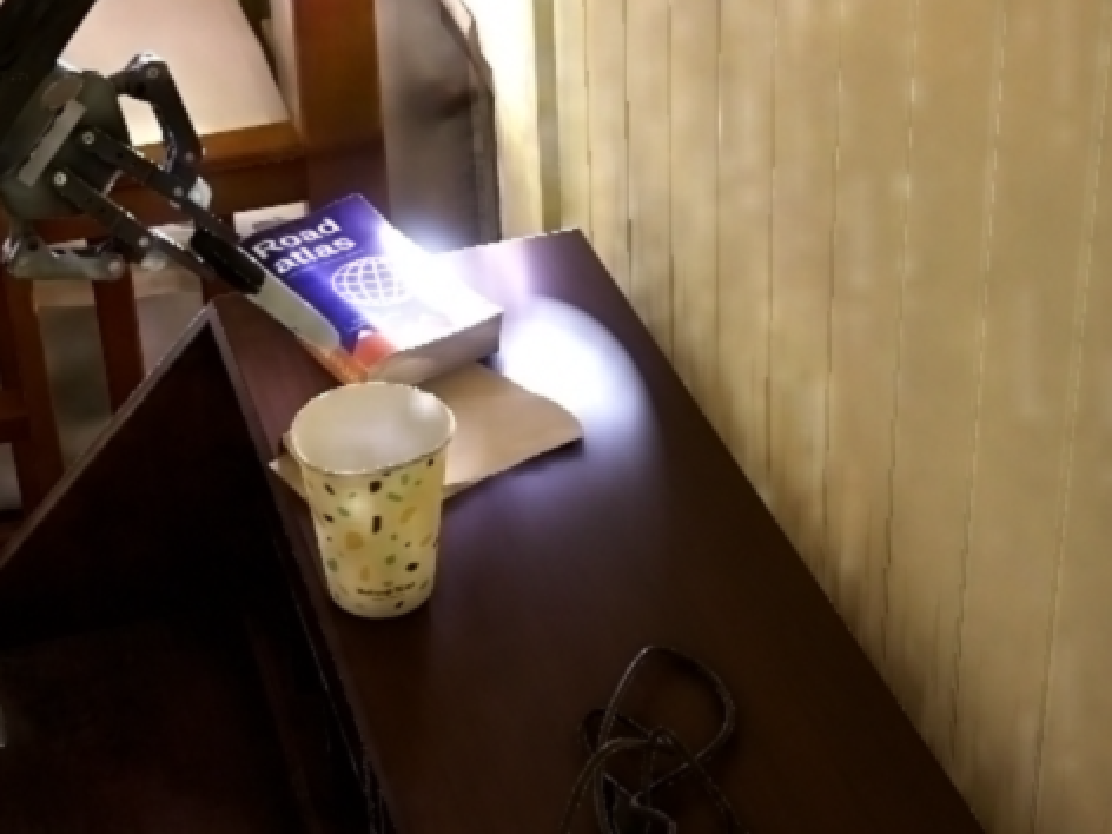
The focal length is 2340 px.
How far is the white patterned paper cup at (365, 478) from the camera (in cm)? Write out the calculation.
Actual size: about 13.0 cm
Edges: (347, 609), (379, 382)
Apparent size = sqrt((379 - 347)^2 + (609 - 382)^2) = 229 px
Depth = focal length * actual size / apparent size = 2340 * 13.0 / 229 = 132.8 cm
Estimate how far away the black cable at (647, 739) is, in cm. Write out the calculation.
Actual size: about 7.6 cm
Edges: (577, 739), (725, 739)
Apparent size = 725 - 577 = 148 px
Depth = focal length * actual size / apparent size = 2340 * 7.6 / 148 = 120.2 cm
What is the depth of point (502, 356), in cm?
153.8
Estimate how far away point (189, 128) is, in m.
1.188
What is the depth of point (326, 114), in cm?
211.8
